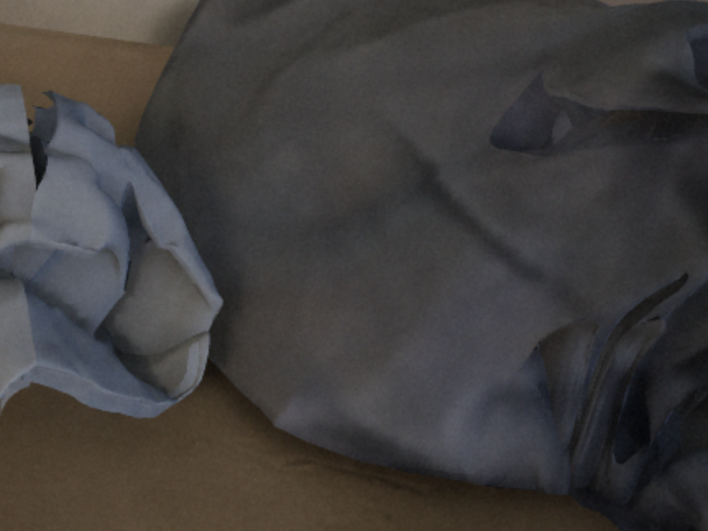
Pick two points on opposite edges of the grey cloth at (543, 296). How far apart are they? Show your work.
Actual size ≈ 15.2 cm
Endpoints: (468, 481), (665, 0)
Size in the image = √((665 − 468)² + (481 − 0)²) = 520 px
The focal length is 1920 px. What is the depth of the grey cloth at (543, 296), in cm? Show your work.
Distance = focal length × actual size ÷ size in the image = 1920 × 15.2 ÷ 520 = 56.1 cm
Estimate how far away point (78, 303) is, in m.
0.560
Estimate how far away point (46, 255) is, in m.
0.542
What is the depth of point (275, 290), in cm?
61.9
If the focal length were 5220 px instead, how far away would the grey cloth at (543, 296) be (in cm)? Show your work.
Distance = focal length × actual size ÷ size in the image = 5220 × 15.2 ÷ 520 = 152.6 cm
